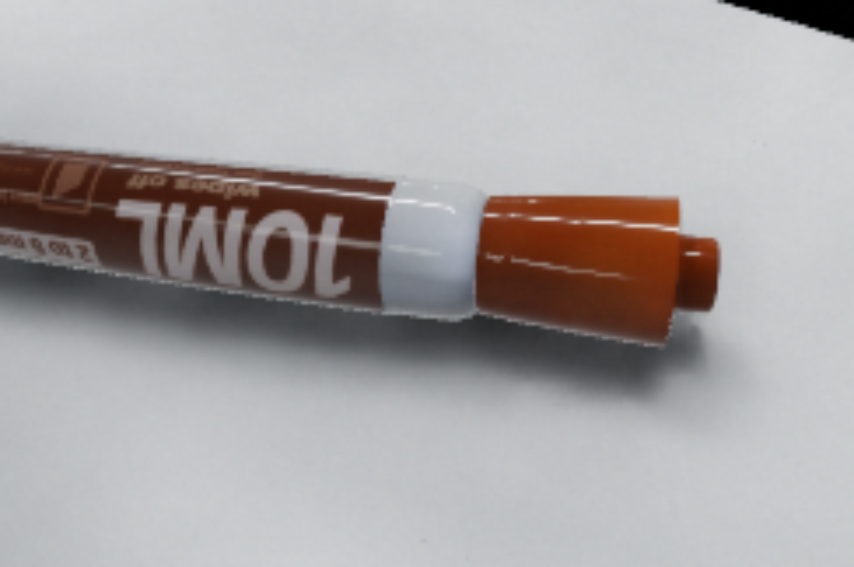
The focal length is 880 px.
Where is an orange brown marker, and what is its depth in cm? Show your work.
Pixel: (131, 229)
Edges: (176, 282), (190, 157)
Size in pixels = √((190 − 176)² + (282 − 157)²) = 126 px
Physical size ≈ 1.6 cm
Distance from the camera = focal length × physical size / size in pixels = 880 × 1.6 / 126 = 11.2 cm
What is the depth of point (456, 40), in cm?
19.6
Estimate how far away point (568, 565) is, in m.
0.079
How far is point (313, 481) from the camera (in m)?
0.088
